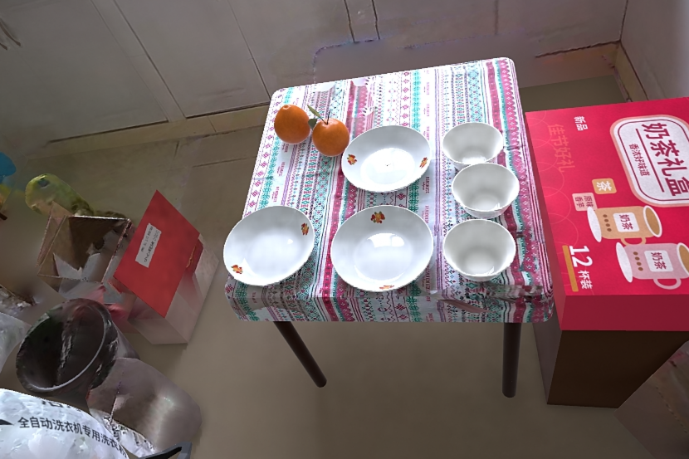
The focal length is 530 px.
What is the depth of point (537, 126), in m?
1.043
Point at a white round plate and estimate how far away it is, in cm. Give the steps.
Location: (402, 236)
Opposite edges: (330, 248), (433, 248)
Size in pixels = 433 − 330 = 103 px
Physical size ≈ 17.7 cm
Depth = focal length × physical size / size in pixels = 530 × 17.7 / 103 = 91.1 cm
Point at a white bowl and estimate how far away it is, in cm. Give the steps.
Location: (477, 246)
Opposite edges: (455, 224), (502, 271)
Size in pixels = √((502 − 455)² + (271 − 224)²) = 66 px
Physical size ≈ 10.9 cm
Depth = focal length × physical size / size in pixels = 530 × 10.9 / 66 = 87.5 cm
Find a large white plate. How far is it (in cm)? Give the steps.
Location: (255, 246)
Opposite edges: (225, 267), (311, 224)
Size in pixels = √((311 − 225)² + (267 − 224)²) = 96 px
Physical size ≈ 17.8 cm
Depth = focal length × physical size / size in pixels = 530 × 17.8 / 96 = 98.3 cm
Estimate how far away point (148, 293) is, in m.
1.435
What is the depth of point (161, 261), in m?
1.491
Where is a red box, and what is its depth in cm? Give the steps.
Location: (159, 280)
Opposite edges: (139, 331), (192, 225)
Size in pixels = √((192 − 139)² + (331 − 225)²) = 119 px
Physical size ≈ 33.7 cm
Depth = focal length × physical size / size in pixels = 530 × 33.7 / 119 = 150.1 cm
